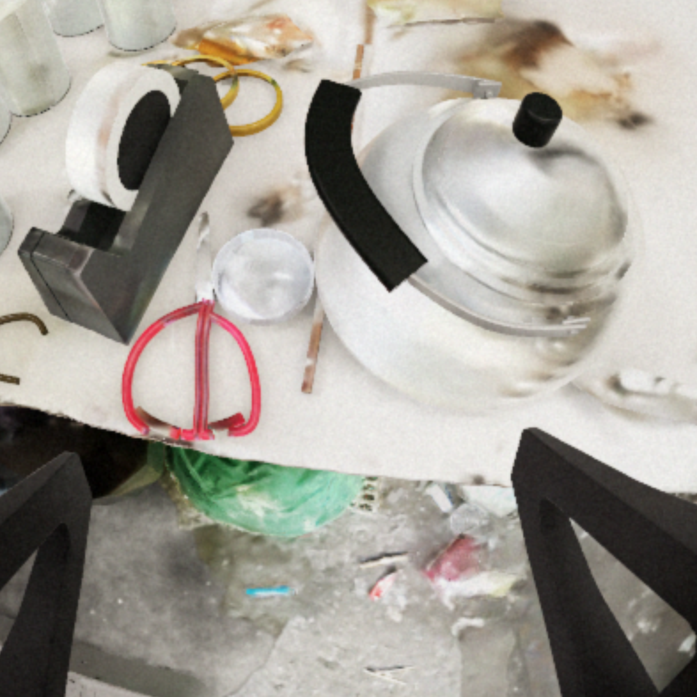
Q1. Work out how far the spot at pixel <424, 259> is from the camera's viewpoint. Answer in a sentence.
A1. Measured from the camera, the spot at pixel <424, 259> is 263 millimeters away.

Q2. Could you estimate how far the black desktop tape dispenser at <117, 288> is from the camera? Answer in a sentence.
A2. Along the camera's viewing axis, the black desktop tape dispenser at <117, 288> is 335 millimeters out.

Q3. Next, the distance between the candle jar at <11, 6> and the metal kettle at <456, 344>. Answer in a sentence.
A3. The actual distance between the candle jar at <11, 6> and the metal kettle at <456, 344> is close to 400 millimeters.

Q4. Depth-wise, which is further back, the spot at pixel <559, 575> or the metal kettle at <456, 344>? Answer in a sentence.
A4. Seen from the camera, of the spot at pixel <559, 575> and the metal kettle at <456, 344> the further one is the metal kettle at <456, 344>.

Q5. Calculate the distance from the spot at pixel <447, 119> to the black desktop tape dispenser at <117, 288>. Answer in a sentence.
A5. A string stretched from the spot at pixel <447, 119> to the black desktop tape dispenser at <117, 288> would measure 221 millimeters.

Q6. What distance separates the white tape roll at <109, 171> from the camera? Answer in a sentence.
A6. The estimated depth of the white tape roll at <109, 171> from the camera is 295 millimeters.

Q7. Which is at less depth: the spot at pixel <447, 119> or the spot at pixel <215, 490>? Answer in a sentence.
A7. Of the spot at pixel <447, 119> and the spot at pixel <215, 490>, the shallower in depth is the spot at pixel <447, 119>.

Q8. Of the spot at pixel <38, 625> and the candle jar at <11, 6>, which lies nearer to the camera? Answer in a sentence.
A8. For the spot at pixel <38, 625> versus the candle jar at <11, 6>, closer to the camera is the spot at pixel <38, 625>.

